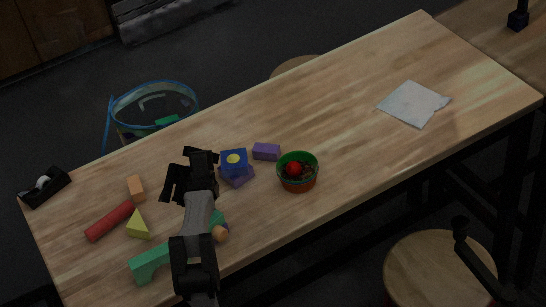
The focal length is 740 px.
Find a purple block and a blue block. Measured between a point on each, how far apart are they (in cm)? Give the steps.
Purple block: pixel (258, 153), depth ≈ 216.7 cm
Blue block: pixel (241, 168), depth ≈ 208.1 cm
Gap across the image ≈ 6.4 cm
Depth gap = 216.7 - 208.1 = 8.6 cm
Total distance = sqrt(gap across the image^2 + depth gap^2) = sqrt(6.4^2 + 8.6^2) = 10.7 cm
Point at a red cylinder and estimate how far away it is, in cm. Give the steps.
Position in the image: (99, 227)
Edge pixels: (87, 237), (132, 204)
Size in pixels = sqrt((132 - 87)^2 + (237 - 204)^2) = 56 px
Physical size ≈ 15.5 cm
Depth = focal length * physical size / size in pixels = 740 * 15.5 / 56 = 204.8 cm
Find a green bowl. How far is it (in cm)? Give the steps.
Position in the image: (309, 156)
Edge pixels: (276, 166), (318, 166)
Size in pixels = 318 - 276 = 42 px
Physical size ≈ 11.8 cm
Depth = focal length * physical size / size in pixels = 740 * 11.8 / 42 = 207.9 cm
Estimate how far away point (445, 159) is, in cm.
219.2
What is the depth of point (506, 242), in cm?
273.0
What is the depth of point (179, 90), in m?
2.592
